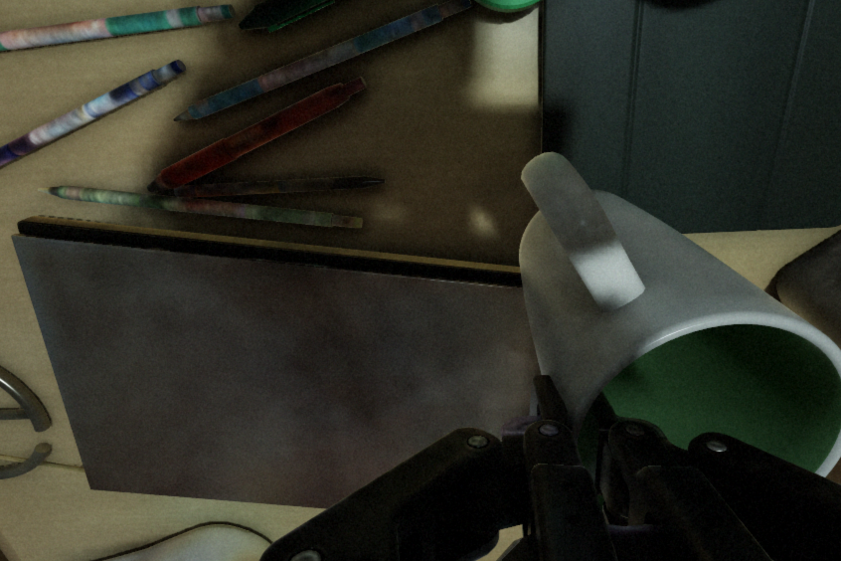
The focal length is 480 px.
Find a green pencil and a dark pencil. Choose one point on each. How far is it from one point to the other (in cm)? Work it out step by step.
Green pencil: pixel (149, 199), depth ≈ 30.3 cm
Dark pencil: pixel (223, 191), depth ≈ 30.1 cm
Gap in the image plane ≈ 4.7 cm
Depth gap = 30.3 − 30.1 = 0.2 cm
Total distance = √(gap in the image plane² + depth gap²) = √(4.7² + 0.2²) = 4.7 cm
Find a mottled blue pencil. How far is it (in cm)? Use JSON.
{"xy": [421, 17], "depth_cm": 25.8}
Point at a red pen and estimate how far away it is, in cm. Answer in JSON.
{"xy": [264, 132], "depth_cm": 28.1}
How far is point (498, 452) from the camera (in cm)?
11.3
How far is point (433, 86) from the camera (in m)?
0.28
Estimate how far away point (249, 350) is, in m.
0.33
